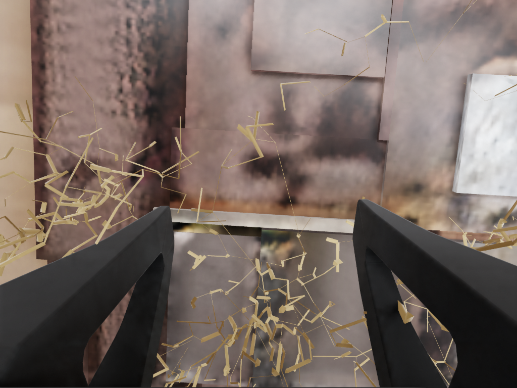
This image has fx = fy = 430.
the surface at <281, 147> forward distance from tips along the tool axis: 78mm
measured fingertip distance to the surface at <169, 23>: 119mm
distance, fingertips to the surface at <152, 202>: 100mm
